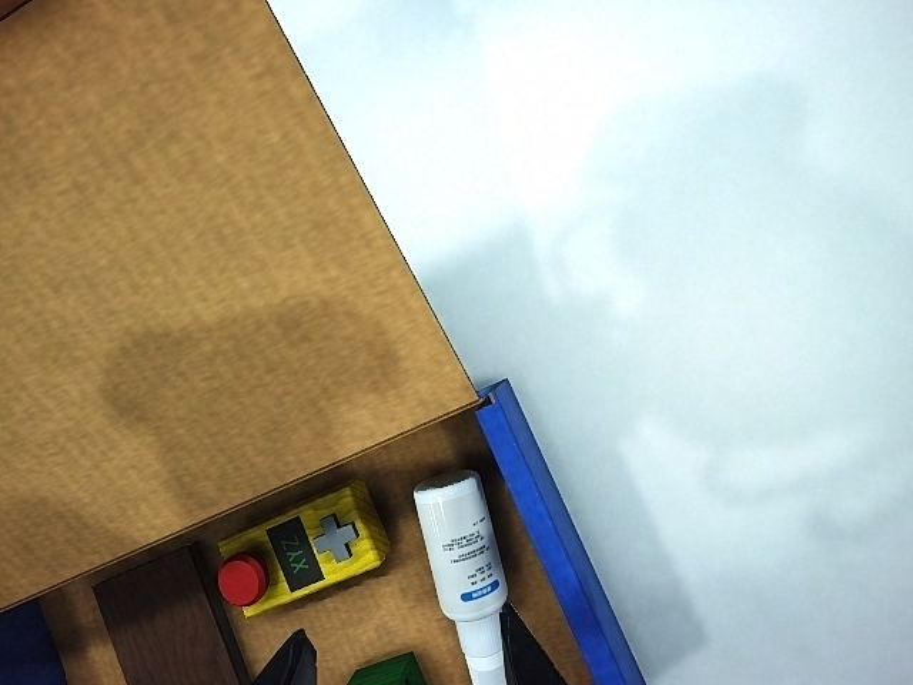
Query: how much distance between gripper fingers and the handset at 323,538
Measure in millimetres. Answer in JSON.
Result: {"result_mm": 127}
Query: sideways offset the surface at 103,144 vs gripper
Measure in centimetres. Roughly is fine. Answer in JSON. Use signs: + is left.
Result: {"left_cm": 8}
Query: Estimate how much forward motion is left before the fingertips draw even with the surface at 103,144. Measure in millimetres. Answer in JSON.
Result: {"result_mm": 54}
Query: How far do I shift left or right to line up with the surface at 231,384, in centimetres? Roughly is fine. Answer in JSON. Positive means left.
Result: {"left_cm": 6}
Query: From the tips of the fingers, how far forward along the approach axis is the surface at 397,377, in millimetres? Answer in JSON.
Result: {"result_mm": 61}
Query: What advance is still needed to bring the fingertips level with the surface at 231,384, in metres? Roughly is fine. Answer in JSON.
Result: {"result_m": 0.06}
